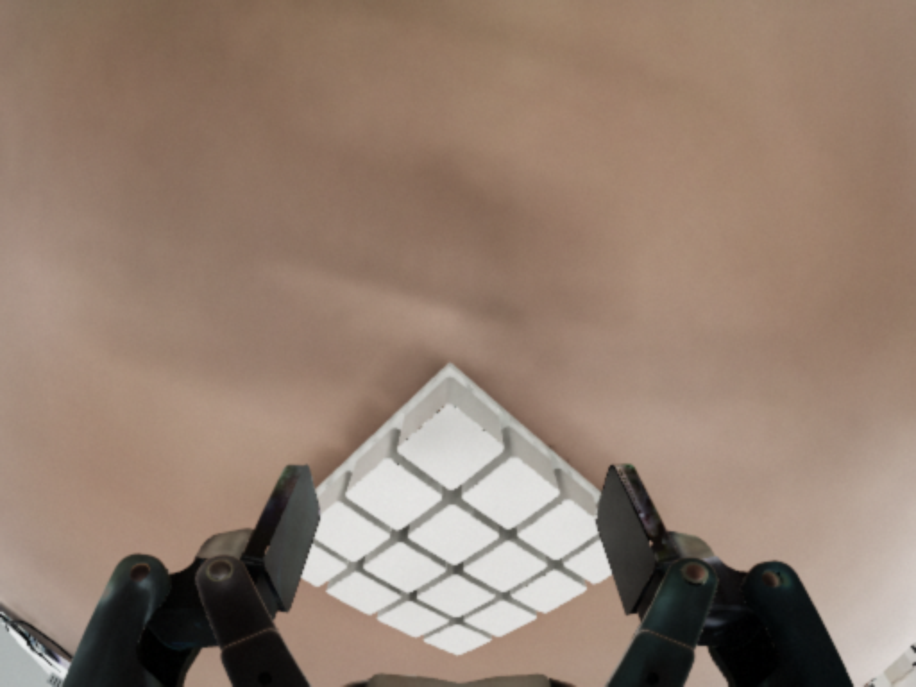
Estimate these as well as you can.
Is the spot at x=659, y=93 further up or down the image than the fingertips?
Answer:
up
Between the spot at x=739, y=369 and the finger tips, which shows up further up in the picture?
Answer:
the spot at x=739, y=369
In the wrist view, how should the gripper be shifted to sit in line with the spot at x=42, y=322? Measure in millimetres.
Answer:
223 left, 35 up
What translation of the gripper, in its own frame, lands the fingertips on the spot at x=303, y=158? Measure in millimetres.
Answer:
53 left, 93 up, 43 forward
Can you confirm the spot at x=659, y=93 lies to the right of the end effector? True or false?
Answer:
true
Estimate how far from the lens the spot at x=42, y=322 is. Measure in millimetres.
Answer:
156
